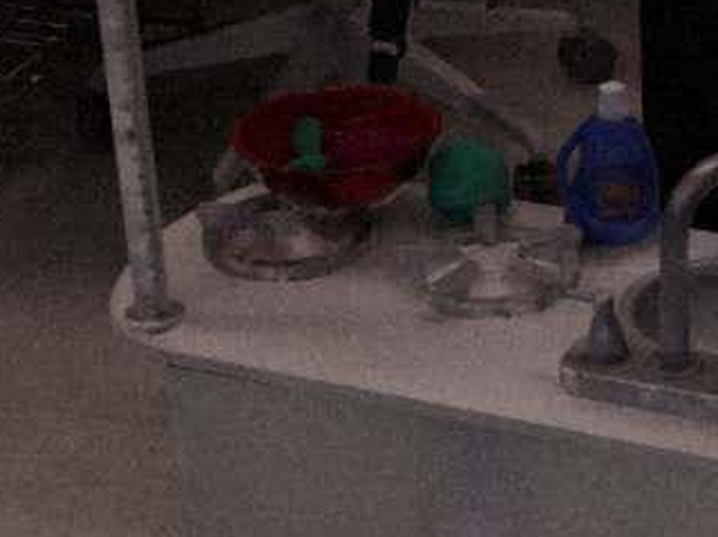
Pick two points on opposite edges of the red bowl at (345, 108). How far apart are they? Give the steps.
Real size ≈ 14.2 cm
Opposite edges: (237, 149), (429, 149)
Size in the image = 429 − 237 = 192 px
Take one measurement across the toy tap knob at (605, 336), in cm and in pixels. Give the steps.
Real size ≈ 5.0 cm
Opposite edges: (588, 293), (615, 362)
Size in the image = √((615 − 588)² + (362 − 293)²) = 74 px
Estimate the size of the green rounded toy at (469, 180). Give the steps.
Real size ≈ 6.3 cm
Opposite edges: (469, 140), (469, 223)
Size in the image = 223 − 140 = 83 px
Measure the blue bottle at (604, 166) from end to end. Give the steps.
Real size ≈ 9.7 cm
Opposite edges: (597, 120), (618, 245)
Size in the image = √((618 − 597)² + (245 − 120)²) = 127 px
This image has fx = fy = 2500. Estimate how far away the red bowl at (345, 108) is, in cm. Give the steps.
Depth = focal length × real size / size in the image = 2500 × 14.2 / 192 = 184.9 cm
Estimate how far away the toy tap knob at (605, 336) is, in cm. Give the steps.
Depth = focal length × real size / size in the image = 2500 × 5.0 / 74 = 168.9 cm
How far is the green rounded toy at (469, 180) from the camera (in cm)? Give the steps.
Depth = focal length × real size / size in the image = 2500 × 6.3 / 83 = 189.8 cm
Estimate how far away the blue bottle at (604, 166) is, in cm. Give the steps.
Depth = focal length × real size / size in the image = 2500 × 9.7 / 127 = 190.9 cm
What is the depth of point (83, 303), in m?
2.746
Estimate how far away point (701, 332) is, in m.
1.857
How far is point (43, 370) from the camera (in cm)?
261.6
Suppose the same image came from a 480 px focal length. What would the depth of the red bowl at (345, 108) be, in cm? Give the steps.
Depth = focal length × real size / size in the image = 480 × 14.2 / 192 = 35.5 cm
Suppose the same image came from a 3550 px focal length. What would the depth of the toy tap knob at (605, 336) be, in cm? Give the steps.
Depth = focal length × real size / size in the image = 3550 × 5.0 / 74 = 239.9 cm
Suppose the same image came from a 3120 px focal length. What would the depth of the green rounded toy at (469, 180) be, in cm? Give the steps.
Depth = focal length × real size / size in the image = 3120 × 6.3 / 83 = 236.8 cm
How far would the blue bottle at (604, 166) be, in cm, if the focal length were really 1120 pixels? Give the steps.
Depth = focal length × real size / size in the image = 1120 × 9.7 / 127 = 85.5 cm
